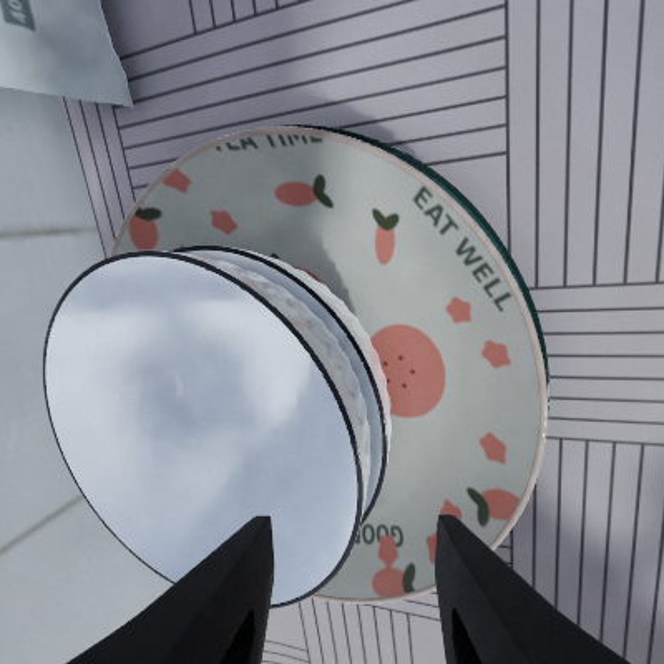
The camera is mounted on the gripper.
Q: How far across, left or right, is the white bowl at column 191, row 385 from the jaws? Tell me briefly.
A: 0.069 meters to the left, approximately.
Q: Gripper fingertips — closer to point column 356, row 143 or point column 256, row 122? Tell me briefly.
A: Looks like point column 356, row 143.
